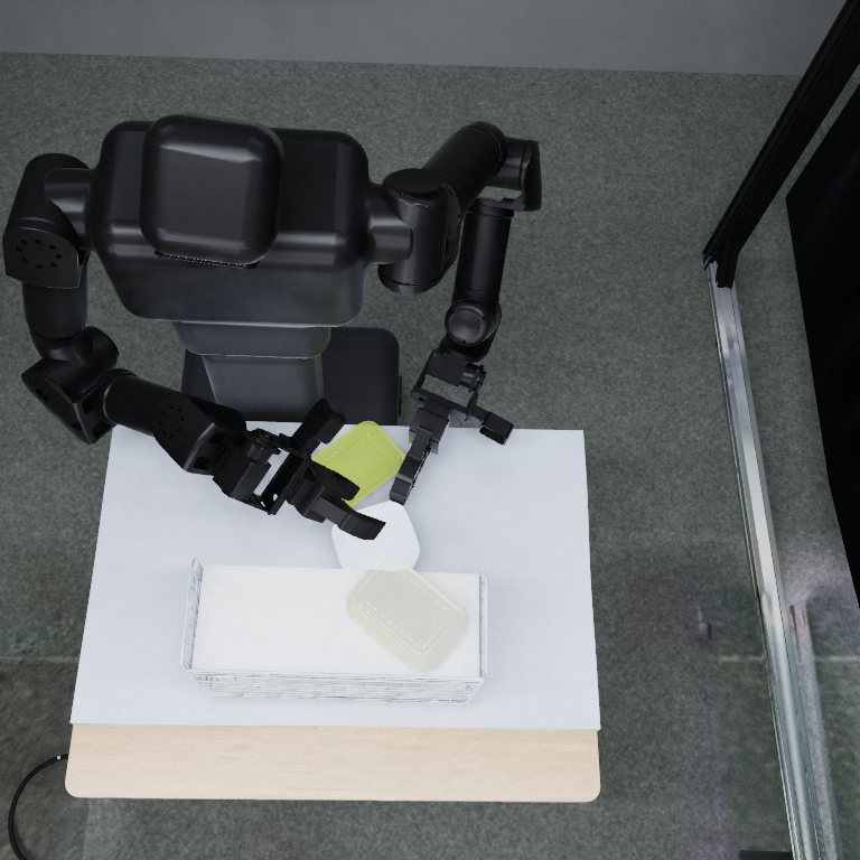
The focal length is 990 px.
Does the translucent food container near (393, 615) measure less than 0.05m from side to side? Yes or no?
No.
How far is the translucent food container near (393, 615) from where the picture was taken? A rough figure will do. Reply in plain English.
1.3m.
